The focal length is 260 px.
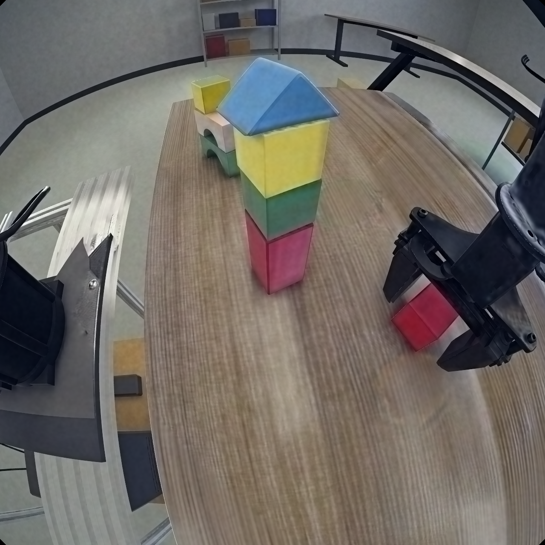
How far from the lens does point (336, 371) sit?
0.16m

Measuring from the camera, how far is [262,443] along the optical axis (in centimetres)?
13.3

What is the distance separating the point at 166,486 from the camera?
0.378 feet

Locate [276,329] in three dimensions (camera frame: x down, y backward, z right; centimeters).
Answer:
(3.8, -17.2, 0.3)

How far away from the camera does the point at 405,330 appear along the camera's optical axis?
0.16 m

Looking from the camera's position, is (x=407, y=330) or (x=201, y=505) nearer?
(x=201, y=505)

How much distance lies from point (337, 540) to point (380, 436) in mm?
76

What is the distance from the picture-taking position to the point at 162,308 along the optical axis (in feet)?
0.59

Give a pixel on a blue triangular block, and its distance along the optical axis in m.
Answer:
(262, 109), 0.074 m

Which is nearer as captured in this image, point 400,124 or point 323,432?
point 323,432

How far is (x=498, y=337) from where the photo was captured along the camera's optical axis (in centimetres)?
10.0

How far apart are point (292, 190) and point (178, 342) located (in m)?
0.12

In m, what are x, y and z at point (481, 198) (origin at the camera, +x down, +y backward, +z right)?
(-0.095, -0.251, 0.267)

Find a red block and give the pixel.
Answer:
[286, 254]

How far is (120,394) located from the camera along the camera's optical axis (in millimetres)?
589

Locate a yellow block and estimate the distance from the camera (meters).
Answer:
(295,149), 0.092 meters

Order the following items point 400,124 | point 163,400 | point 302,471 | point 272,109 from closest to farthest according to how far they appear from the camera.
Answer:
1. point 272,109
2. point 302,471
3. point 163,400
4. point 400,124

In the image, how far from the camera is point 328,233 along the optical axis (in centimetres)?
21.4

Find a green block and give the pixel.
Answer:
[292,205]

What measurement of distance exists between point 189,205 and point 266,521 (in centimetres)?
25.6

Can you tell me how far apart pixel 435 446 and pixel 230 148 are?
29.3 centimetres
